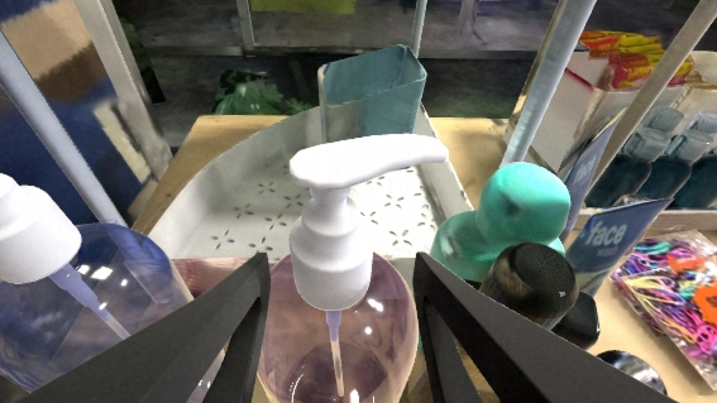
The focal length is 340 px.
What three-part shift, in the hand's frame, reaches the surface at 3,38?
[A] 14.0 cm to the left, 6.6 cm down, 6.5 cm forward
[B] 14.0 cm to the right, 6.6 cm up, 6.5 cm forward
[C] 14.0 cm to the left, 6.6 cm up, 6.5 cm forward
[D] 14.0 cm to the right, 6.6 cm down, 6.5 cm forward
[C]

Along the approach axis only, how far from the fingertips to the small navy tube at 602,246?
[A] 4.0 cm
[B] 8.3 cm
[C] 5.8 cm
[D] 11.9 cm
[B]

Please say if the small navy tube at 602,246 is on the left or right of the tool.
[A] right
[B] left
[A]

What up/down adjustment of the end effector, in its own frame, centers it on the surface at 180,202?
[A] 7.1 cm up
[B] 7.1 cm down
[B]

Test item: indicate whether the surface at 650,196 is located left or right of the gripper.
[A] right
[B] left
[A]

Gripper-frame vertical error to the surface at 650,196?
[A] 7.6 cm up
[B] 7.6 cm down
[B]

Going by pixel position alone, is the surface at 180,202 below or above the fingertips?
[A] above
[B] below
[A]

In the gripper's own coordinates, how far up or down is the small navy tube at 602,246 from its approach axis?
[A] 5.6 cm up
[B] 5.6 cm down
[B]

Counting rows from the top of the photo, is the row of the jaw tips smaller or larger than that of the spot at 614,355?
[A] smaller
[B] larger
[A]

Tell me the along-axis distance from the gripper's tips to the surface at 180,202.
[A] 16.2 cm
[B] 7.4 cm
[A]

